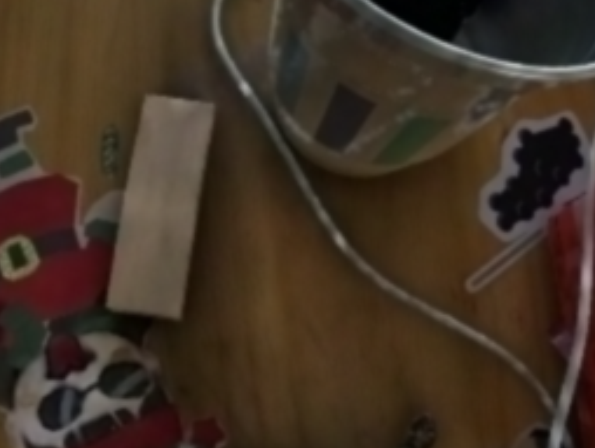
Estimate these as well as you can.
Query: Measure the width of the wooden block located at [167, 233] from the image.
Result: Approximately 2.5cm.
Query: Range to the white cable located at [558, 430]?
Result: That's 13.4cm.
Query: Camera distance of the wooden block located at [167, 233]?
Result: Roughly 19.2cm from the viewpoint.
